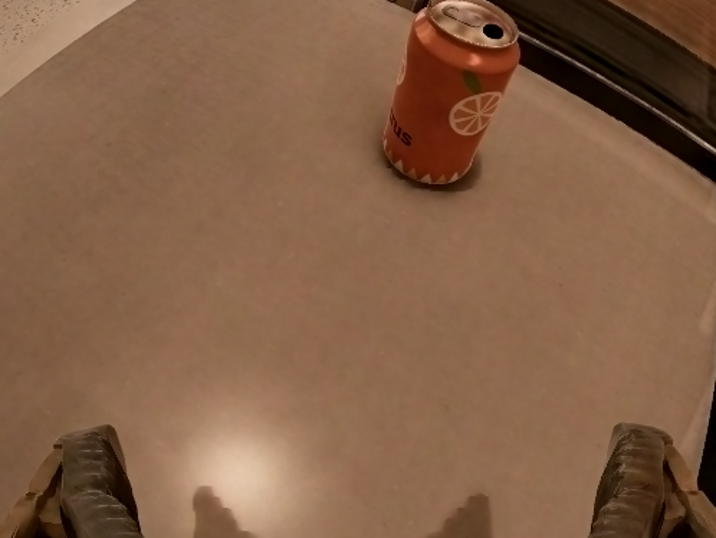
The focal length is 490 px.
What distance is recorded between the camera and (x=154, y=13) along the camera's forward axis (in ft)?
1.288

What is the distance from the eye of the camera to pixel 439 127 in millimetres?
286

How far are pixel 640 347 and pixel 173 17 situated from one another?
47.4 cm

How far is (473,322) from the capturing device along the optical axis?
295 millimetres

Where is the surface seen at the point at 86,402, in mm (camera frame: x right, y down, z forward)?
(-147, 74, 235)

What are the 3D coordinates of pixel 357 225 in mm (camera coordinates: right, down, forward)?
(0, -28, 315)

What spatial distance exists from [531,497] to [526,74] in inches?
14.47

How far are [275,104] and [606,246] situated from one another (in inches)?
10.75

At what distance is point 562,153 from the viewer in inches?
15.00

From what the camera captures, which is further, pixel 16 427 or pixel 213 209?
pixel 213 209

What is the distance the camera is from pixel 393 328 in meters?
0.285

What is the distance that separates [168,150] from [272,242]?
0.345 feet

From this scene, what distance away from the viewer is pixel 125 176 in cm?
30.5

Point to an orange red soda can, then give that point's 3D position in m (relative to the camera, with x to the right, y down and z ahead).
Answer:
(449,81), at (0.050, -0.103, 0.255)

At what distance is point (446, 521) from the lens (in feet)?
0.777

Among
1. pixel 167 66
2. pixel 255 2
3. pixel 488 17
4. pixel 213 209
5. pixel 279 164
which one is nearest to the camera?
pixel 488 17

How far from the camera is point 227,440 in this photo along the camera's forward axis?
24.1 centimetres

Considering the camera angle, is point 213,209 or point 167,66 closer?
point 213,209
